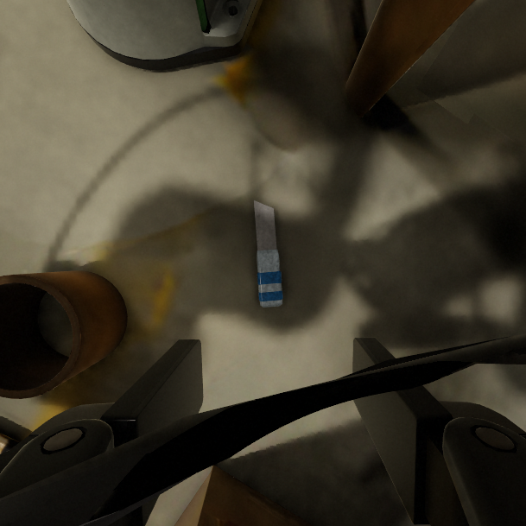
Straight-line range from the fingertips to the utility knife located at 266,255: 15.6 cm.
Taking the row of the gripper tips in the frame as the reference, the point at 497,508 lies below it.
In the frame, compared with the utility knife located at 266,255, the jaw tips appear lower.
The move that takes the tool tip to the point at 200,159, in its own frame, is 7.1 cm left, 11.9 cm up and 16.4 cm forward.
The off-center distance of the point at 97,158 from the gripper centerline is 16.6 cm left.
